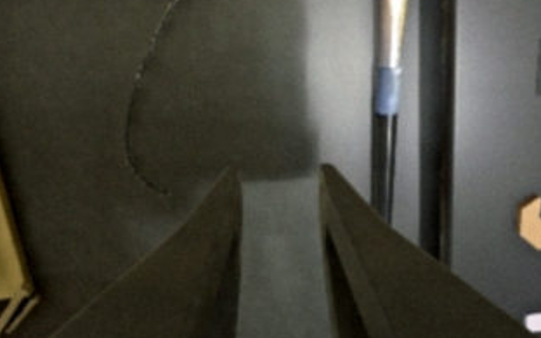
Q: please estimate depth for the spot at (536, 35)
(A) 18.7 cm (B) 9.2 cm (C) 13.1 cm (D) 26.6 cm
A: C
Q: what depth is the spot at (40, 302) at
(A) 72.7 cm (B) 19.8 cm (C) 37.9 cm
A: B
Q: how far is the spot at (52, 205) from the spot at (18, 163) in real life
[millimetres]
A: 20 mm
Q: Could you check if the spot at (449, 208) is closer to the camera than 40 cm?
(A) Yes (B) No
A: A
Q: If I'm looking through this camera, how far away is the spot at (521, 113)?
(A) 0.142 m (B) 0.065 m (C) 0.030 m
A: A
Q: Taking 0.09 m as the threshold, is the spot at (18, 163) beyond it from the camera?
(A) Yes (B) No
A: A
